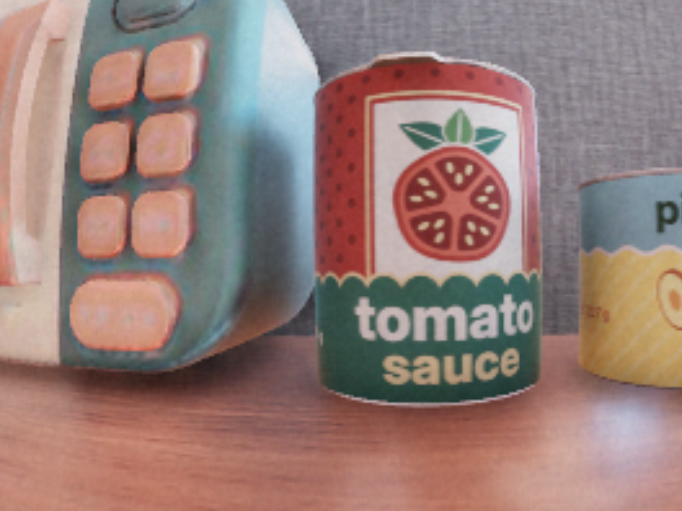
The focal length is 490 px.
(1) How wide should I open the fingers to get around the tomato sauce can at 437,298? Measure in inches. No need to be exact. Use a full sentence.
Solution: The estimated width of the tomato sauce can at 437,298 is 2 inches.
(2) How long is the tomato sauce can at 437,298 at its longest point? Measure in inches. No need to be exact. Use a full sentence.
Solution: End to end, the tomato sauce can at 437,298 spans about 3 inches.
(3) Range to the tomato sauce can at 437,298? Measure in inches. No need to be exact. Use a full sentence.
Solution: The depth of the tomato sauce can at 437,298 is 4 inches.
